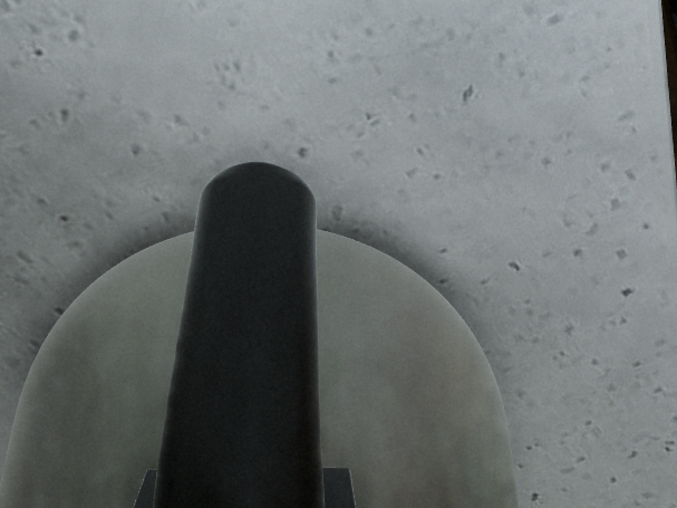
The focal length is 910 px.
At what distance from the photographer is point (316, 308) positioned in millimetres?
178

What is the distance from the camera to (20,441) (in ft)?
0.78

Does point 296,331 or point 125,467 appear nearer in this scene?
point 296,331

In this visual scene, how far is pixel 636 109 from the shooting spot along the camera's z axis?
0.890ft

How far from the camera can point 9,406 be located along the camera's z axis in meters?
0.32

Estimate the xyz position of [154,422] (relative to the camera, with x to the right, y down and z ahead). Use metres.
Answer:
(-0.042, 0.038, 0.207)

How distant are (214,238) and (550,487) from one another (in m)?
0.21

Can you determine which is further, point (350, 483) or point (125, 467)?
point (125, 467)

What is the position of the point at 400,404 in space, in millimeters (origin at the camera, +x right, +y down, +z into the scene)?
(15, 36, 222)

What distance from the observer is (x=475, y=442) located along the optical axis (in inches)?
9.27

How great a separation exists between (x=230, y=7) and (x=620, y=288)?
0.15m

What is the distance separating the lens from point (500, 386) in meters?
0.32

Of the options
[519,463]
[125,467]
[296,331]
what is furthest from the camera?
[519,463]

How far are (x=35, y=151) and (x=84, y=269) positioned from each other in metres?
0.04

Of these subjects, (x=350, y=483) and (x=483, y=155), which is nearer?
(x=350, y=483)

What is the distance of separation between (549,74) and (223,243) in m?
0.13

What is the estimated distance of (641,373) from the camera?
0.32 meters

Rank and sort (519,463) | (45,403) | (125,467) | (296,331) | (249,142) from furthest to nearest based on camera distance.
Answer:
(519,463) > (249,142) > (45,403) > (125,467) > (296,331)

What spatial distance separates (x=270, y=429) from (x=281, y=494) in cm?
1.2

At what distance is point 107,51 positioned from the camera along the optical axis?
0.834ft

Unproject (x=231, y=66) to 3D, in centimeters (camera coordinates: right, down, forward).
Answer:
(-3.1, -5.4, 25.8)

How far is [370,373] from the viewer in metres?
0.23
